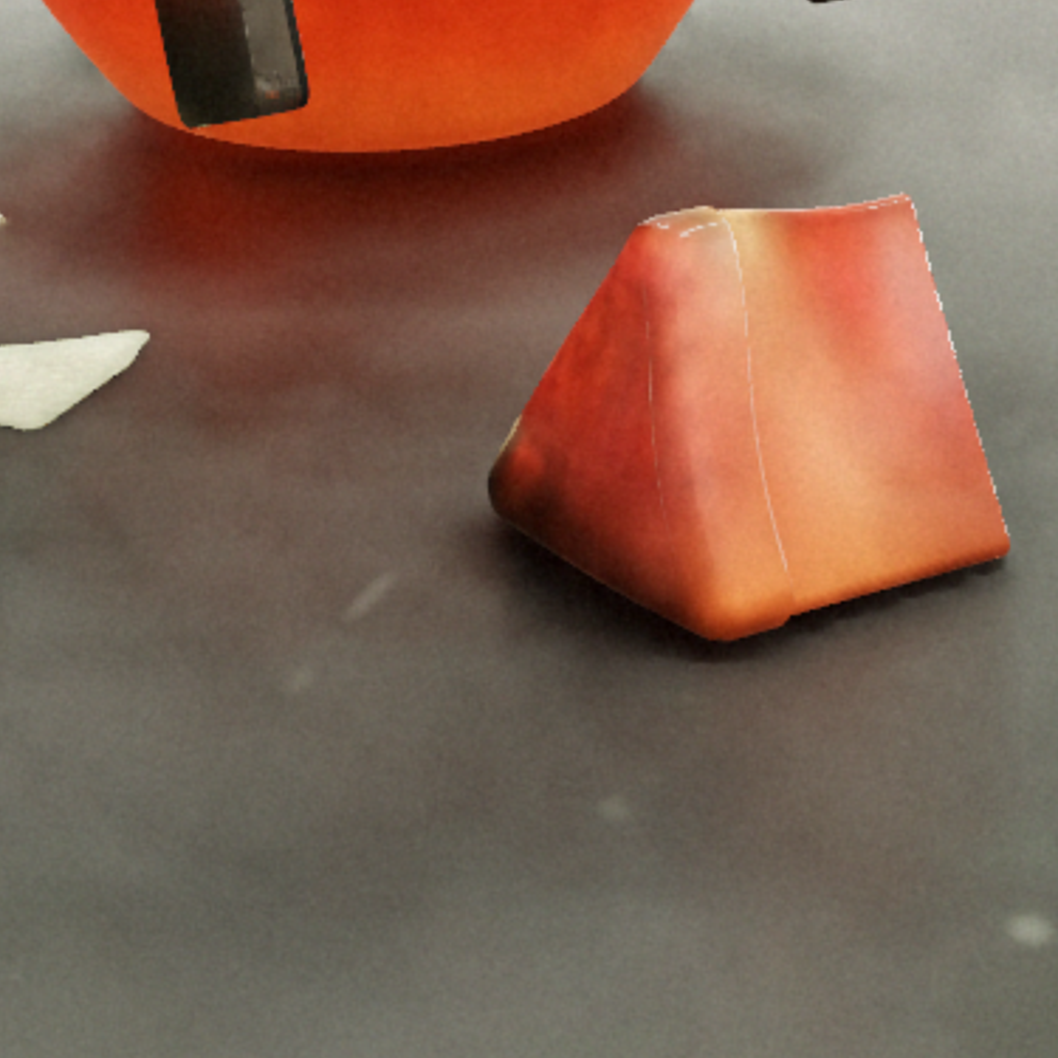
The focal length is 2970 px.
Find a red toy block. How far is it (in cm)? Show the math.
Position in the image: (751, 455)
Edge pixels: (488, 487), (953, 354)
Apparent span = sqrt((953 - 488)^2 + (487 - 354)^2) = 484 px
True span: about 5.8 cm
Distance from the camera = focal length * true span / apparent span = 2970 * 5.8 / 484 = 35.6 cm
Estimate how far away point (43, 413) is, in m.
0.412
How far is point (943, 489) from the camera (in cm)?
34.7
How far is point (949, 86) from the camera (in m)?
0.538
